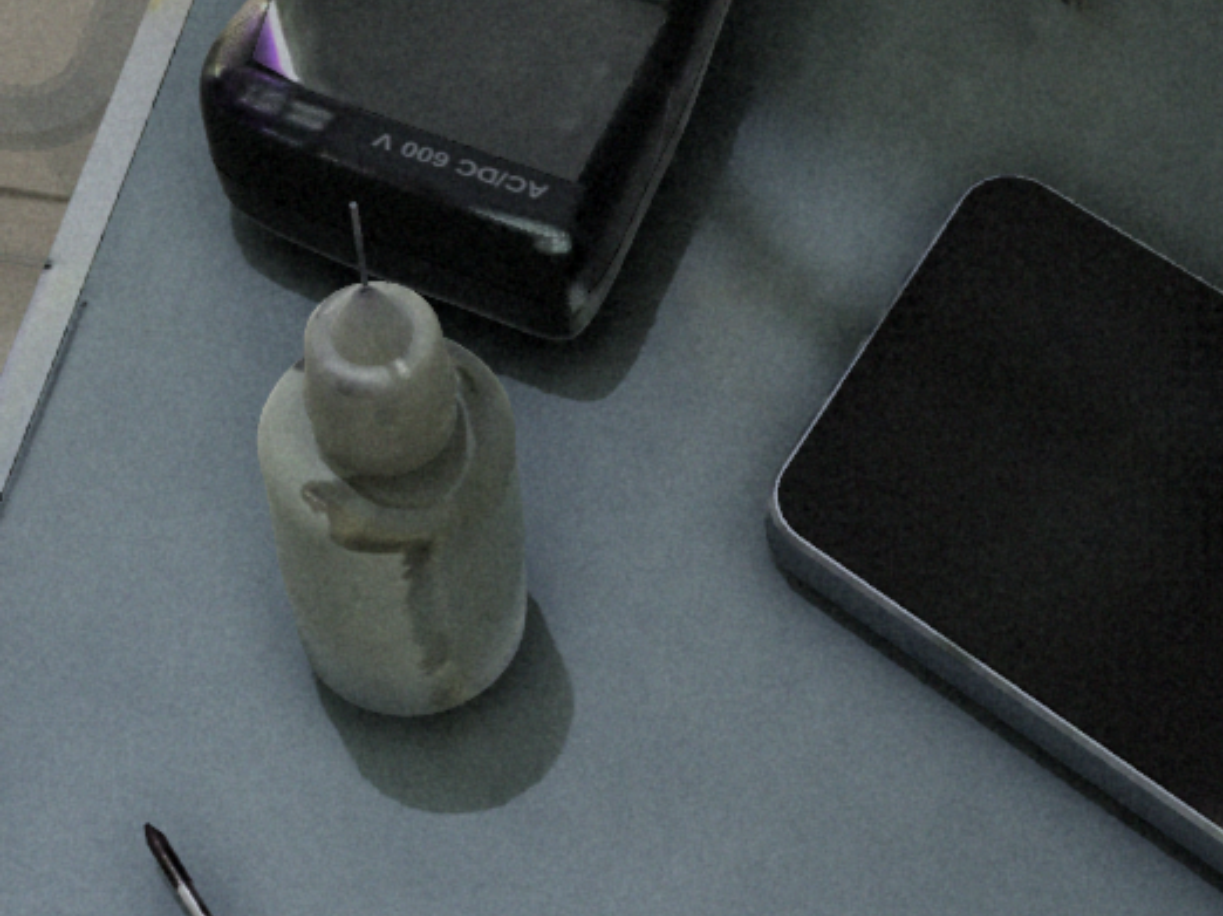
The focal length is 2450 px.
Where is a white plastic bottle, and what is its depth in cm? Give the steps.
Position in the image: (429, 572)
Edge pixels: (276, 547), (524, 514)
Size in pixels = √((524 − 276)² + (547 − 514)²) = 250 px
Actual size ≈ 3.0 cm
Distance from the camera = focal length × actual size / size in pixels = 2450 × 3.0 / 250 = 29.4 cm
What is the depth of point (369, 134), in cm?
33.4
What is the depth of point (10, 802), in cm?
31.5
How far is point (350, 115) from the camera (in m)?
0.34
